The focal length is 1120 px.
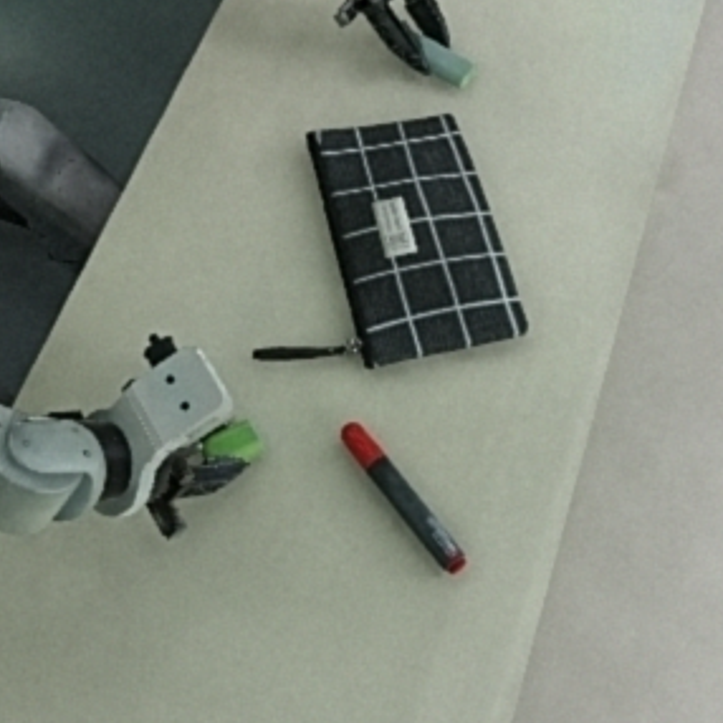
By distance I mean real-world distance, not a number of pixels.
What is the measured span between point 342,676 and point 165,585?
0.131m

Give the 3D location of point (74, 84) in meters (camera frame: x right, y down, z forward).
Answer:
(-0.491, -0.474, 1.926)

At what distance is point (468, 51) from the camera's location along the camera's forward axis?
96.8 centimetres

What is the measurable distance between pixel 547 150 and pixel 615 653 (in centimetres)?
41.1

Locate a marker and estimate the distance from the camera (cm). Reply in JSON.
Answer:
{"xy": [425, 516], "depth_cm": 75.1}

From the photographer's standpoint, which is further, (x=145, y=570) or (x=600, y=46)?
(x=600, y=46)

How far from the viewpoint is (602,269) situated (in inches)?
34.36

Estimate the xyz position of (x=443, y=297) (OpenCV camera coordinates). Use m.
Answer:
(0.060, -0.047, 0.829)

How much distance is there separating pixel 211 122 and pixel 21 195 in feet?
0.705

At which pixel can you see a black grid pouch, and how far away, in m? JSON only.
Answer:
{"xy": [390, 246], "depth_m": 0.845}

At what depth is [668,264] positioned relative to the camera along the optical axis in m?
0.878

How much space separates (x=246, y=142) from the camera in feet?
2.988

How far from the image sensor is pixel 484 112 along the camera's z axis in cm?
93.8

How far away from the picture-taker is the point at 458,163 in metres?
0.890

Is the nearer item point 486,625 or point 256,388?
point 486,625

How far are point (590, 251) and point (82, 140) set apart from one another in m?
1.217

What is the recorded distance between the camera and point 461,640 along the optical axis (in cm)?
73.2

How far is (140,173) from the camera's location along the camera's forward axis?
0.891 m

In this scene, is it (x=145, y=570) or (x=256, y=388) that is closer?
(x=145, y=570)
